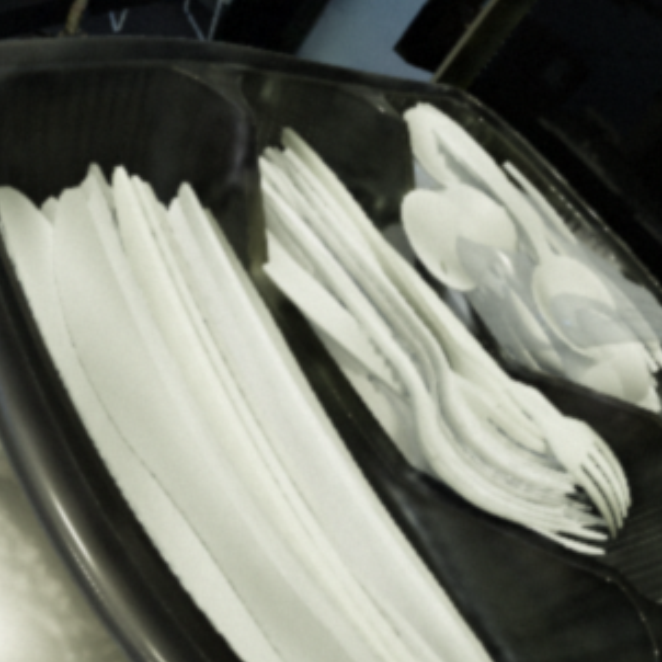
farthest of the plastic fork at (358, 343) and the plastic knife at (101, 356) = plastic fork
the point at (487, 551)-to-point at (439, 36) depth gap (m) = 0.325
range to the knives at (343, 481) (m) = 0.118
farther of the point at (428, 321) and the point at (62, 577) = point at (428, 321)
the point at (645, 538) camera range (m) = 0.145
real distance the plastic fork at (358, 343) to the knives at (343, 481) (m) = 0.049
